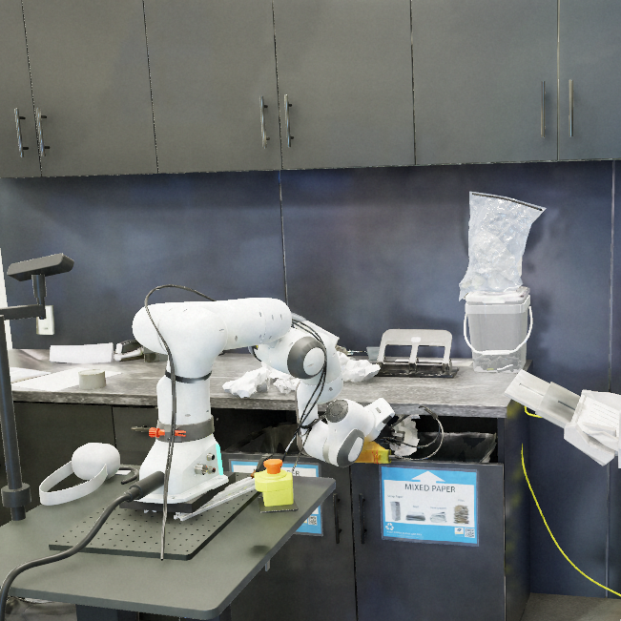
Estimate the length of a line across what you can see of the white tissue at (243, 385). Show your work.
True size ~ 13.9 cm
Edge pixels: (225, 391), (269, 377)
Apparent size = sqrt((269 - 225)**2 + (391 - 377)**2) = 46 px
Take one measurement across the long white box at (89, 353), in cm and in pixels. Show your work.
True size ~ 22.4 cm
Edge pixels: (49, 355), (113, 352)
Apparent size = sqrt((113 - 49)**2 + (355 - 352)**2) = 64 px
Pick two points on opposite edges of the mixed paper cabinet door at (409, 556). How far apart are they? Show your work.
True size ~ 45.6 cm
Edge pixels: (354, 557), (504, 555)
Apparent size = sqrt((504 - 354)**2 + (557 - 555)**2) = 150 px
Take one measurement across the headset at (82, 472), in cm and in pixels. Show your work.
True size ~ 22.3 cm
Edge pixels: (43, 504), (114, 446)
Apparent size = sqrt((114 - 43)**2 + (504 - 446)**2) = 92 px
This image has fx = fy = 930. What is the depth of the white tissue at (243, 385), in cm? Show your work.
Distance from the camera = focal length * true size / apparent size = 930 * 13.9 / 46 = 281.0 cm
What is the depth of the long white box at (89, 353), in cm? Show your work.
Distance from the camera = focal length * true size / apparent size = 930 * 22.4 / 64 = 325.5 cm
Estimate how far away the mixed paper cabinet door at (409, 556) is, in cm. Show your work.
Distance from the camera = focal length * true size / apparent size = 930 * 45.6 / 150 = 282.7 cm
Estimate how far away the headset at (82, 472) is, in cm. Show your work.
Distance from the camera = focal length * true size / apparent size = 930 * 22.3 / 92 = 225.4 cm
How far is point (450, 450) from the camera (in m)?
3.097
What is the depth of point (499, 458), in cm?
266.2
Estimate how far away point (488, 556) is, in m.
2.711
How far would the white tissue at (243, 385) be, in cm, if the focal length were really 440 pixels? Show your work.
Distance from the camera = focal length * true size / apparent size = 440 * 13.9 / 46 = 133.0 cm
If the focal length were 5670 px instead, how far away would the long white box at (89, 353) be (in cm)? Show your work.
Distance from the camera = focal length * true size / apparent size = 5670 * 22.4 / 64 = 1984.5 cm
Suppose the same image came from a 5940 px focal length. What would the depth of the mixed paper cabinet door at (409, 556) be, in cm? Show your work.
Distance from the camera = focal length * true size / apparent size = 5940 * 45.6 / 150 = 1805.8 cm
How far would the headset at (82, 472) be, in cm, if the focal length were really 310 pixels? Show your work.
Distance from the camera = focal length * true size / apparent size = 310 * 22.3 / 92 = 75.1 cm
